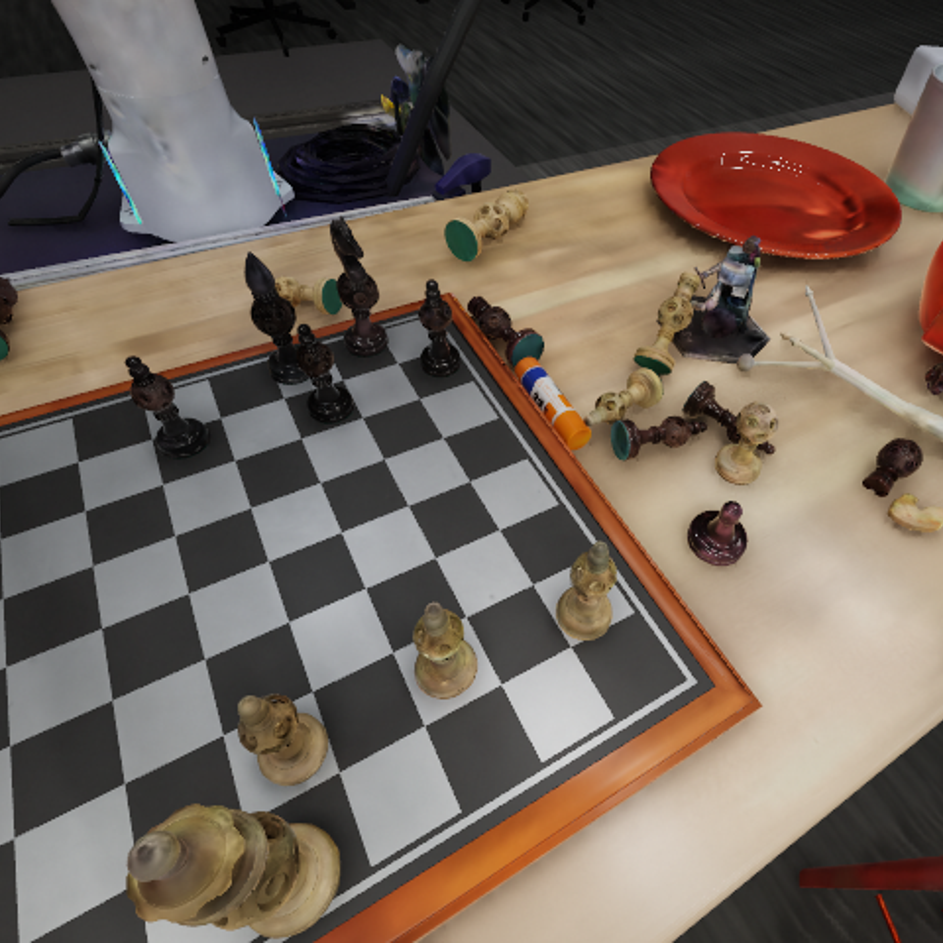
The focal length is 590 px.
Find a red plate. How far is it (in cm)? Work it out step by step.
Location: (837, 199)
Edge pixels: (652, 164), (899, 226)
Size in the image = √((899 − 652)² + (226 − 164)²) = 255 px
True size ≈ 25.5 cm
Depth = focal length × true size / size in the image = 590 × 25.5 / 255 = 59.0 cm
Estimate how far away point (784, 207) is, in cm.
63.2
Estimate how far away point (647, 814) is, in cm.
27.5
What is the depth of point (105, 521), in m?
0.327
